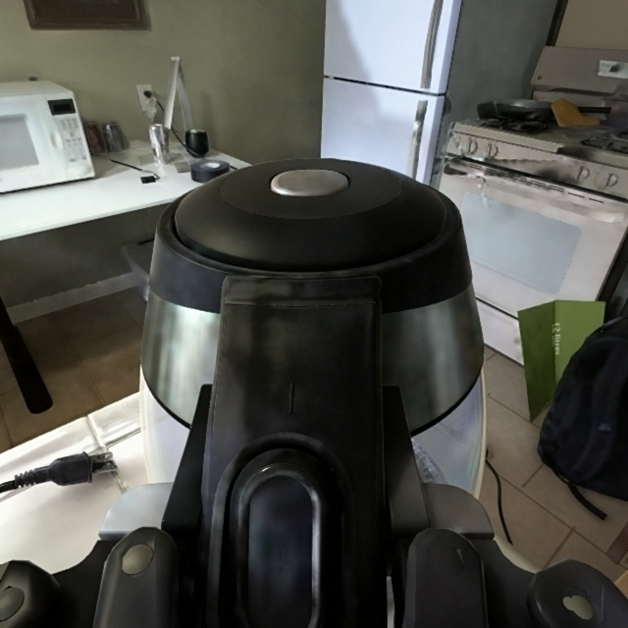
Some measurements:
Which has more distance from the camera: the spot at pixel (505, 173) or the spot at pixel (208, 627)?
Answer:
The spot at pixel (505, 173)
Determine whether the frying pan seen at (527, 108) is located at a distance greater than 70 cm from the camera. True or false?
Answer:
True
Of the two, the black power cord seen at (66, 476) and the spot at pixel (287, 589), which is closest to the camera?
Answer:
The spot at pixel (287, 589)
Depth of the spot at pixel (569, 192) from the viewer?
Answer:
152.9 cm
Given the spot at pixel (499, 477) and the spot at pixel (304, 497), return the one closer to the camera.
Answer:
The spot at pixel (304, 497)
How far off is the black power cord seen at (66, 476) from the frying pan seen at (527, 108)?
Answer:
194.7 cm
